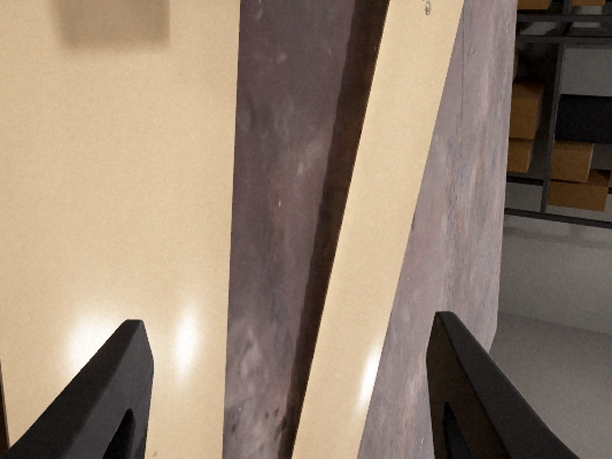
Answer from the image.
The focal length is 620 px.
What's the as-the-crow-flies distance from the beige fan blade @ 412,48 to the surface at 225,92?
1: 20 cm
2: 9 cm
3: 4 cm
1
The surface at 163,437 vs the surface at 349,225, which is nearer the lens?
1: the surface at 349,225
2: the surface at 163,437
2
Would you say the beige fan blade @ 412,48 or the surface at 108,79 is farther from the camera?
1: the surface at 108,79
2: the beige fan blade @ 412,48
2
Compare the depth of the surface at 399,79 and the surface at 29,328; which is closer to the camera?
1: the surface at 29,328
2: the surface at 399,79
1
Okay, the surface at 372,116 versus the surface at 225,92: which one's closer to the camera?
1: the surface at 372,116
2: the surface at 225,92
2
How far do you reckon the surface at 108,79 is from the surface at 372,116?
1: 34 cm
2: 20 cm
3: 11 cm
2
